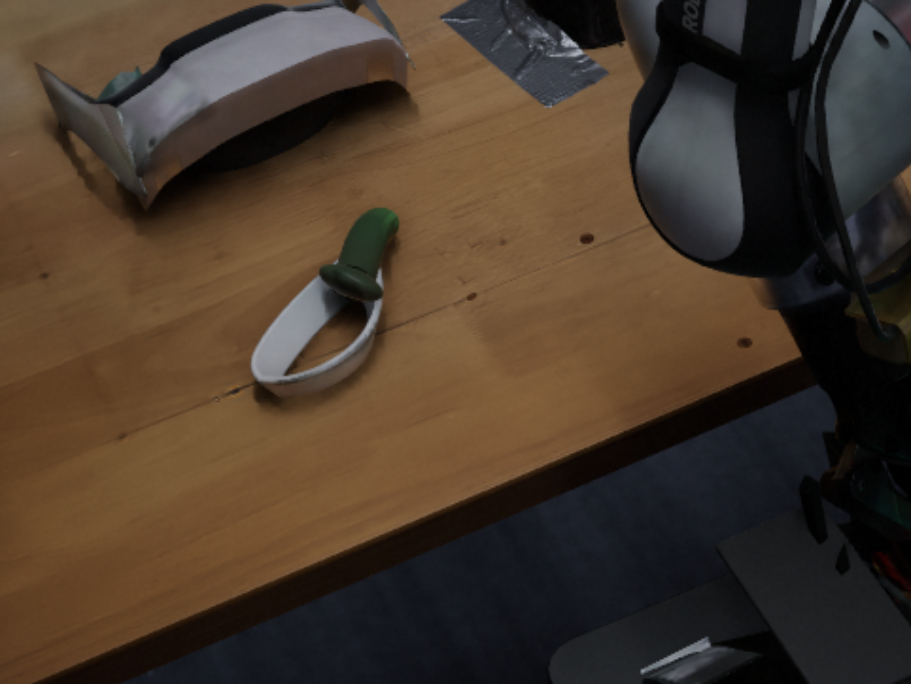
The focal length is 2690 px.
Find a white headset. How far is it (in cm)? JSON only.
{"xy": [157, 131], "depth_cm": 156.1}
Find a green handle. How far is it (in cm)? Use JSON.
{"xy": [360, 267], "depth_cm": 152.0}
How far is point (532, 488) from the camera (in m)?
1.46
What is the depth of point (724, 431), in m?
2.64
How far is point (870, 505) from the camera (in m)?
1.29
